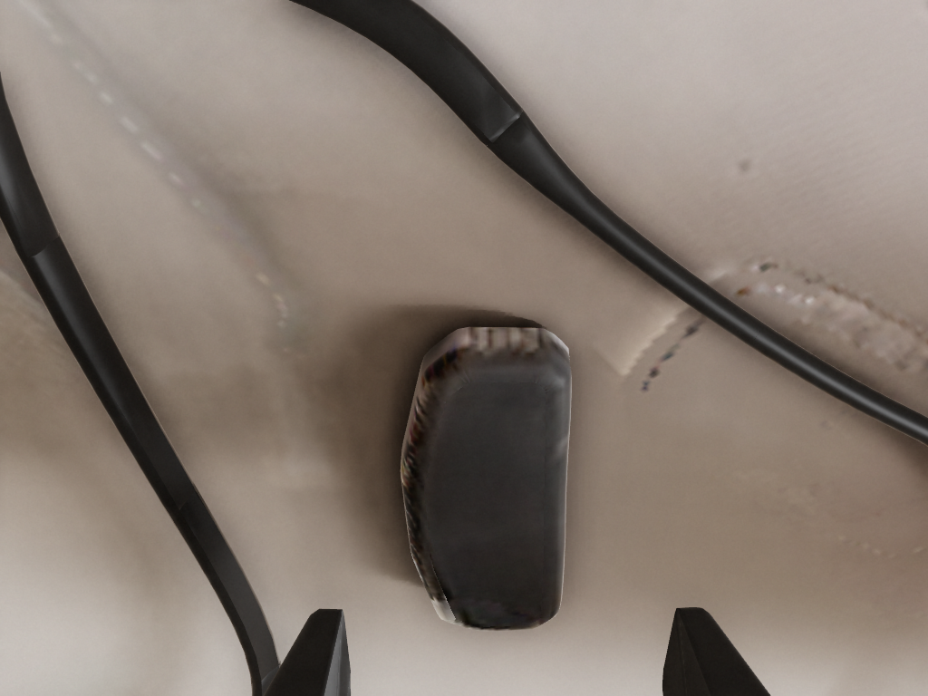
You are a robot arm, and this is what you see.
fingertip-to-black cord near <490, 111> distance (metres)	0.059
the dark grey block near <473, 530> fingertip range (metres)	0.017
TCP approach distance the spot at pixel <187, 520> (metres)	0.011
the spot at pixel <240, 568> lateral position vs fingertips (metres; count right as positive)	-0.033
TCP approach distance the spot at pixel <62, 297> (metres)	0.009
end effector approach offset of the spot at pixel <240, 568> (metres)	0.014
